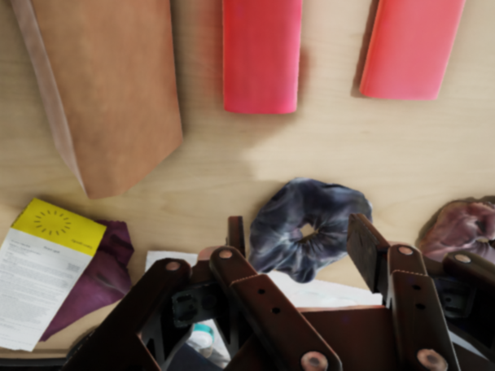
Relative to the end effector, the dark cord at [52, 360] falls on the left.
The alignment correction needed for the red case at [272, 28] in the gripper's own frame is 11mm to the left and 97mm up.
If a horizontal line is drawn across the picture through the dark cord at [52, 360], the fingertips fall above it.
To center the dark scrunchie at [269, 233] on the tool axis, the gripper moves 7mm to the left and 35mm down.
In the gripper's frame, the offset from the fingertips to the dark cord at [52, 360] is 210mm to the left, 187mm down and 111mm forward.
